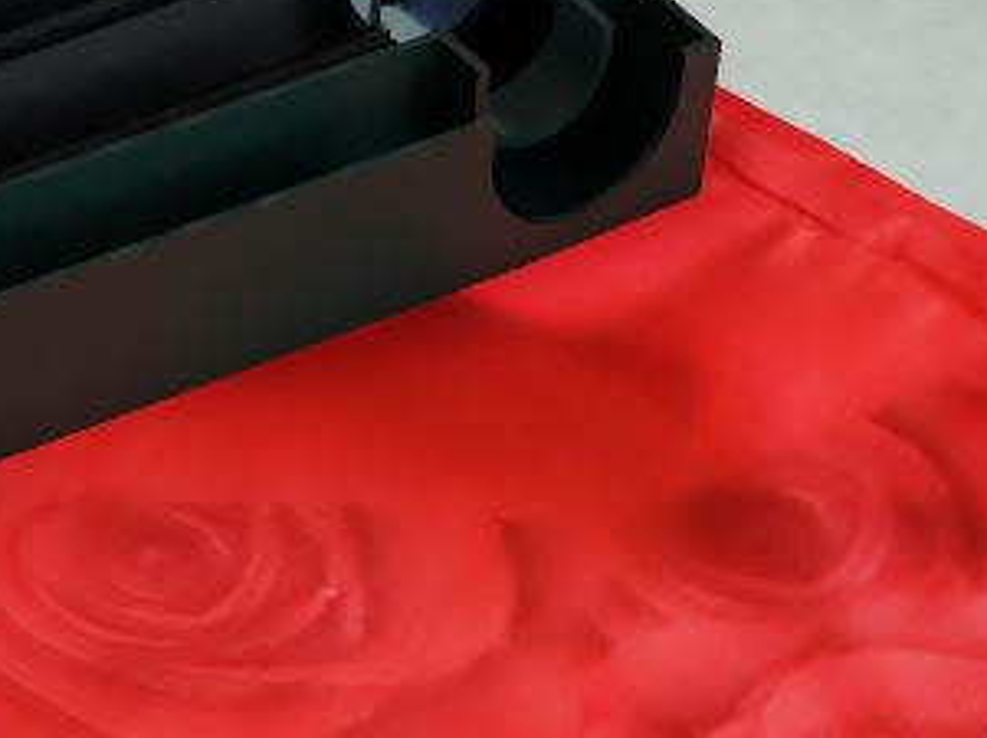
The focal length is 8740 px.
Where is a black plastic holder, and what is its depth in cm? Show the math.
Location: (503, 175)
Edge pixels: (55, 164), (144, 406)
Size in pixels = sqrt((144 - 55)^2 + (406 - 164)^2) = 258 px
Physical size: about 3.7 cm
Distance from the camera = focal length * physical size / size in pixels = 8740 * 3.7 / 258 = 125.3 cm
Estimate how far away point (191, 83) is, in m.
1.277
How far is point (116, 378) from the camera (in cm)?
122.7
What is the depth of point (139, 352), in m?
1.227
